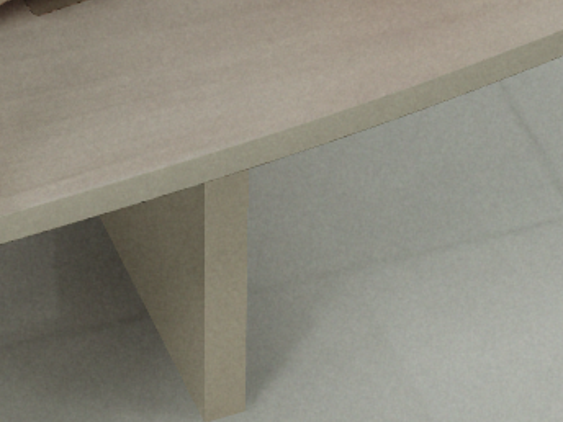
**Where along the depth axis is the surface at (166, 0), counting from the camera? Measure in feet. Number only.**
8.8

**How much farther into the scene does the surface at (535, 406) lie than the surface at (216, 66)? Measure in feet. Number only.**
2.3

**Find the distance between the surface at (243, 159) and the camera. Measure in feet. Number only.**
8.4

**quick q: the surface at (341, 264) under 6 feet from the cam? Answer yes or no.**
no

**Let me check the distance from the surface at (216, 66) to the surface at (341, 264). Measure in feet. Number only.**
2.9

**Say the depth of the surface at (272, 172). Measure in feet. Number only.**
11.7

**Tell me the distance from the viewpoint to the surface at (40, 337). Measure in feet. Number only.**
11.1

